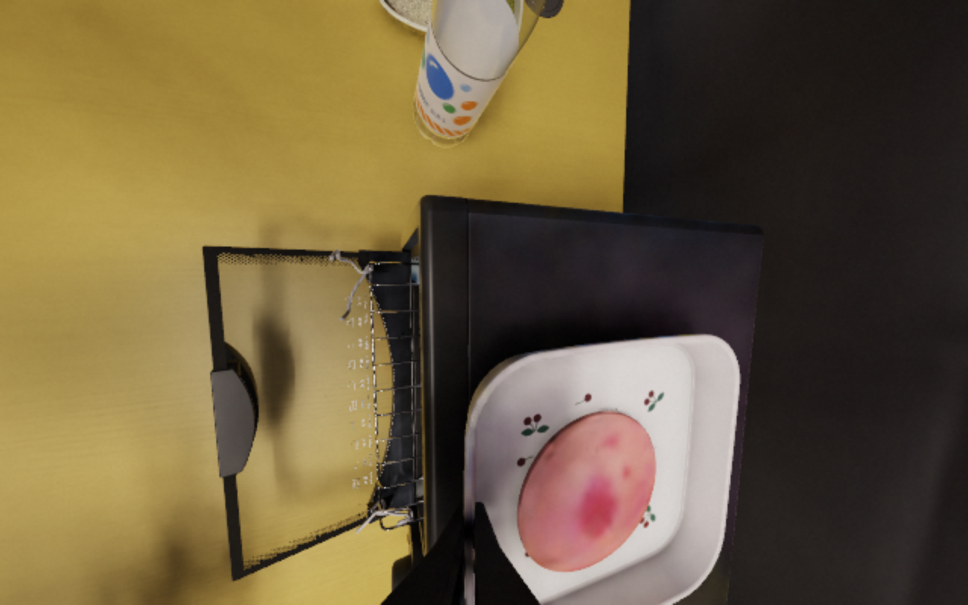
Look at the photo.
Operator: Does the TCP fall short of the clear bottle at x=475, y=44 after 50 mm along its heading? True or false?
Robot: True.
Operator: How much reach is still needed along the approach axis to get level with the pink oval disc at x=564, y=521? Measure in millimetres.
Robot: The forward offset of the pink oval disc from the gripper's fingertips along the tool axis is 16 mm.
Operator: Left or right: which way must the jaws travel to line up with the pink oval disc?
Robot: To line up with the pink oval disc, the gripper must shift right.
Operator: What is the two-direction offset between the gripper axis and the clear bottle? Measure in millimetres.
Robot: Lining the jaws up with the clear bottle requires a translation of 1 mm right and 236 mm up.
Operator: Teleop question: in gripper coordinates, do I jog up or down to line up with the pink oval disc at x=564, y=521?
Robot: In the tool frame, pointing straight at the pink oval disc at x=564, y=521 requires the gripper to move down.
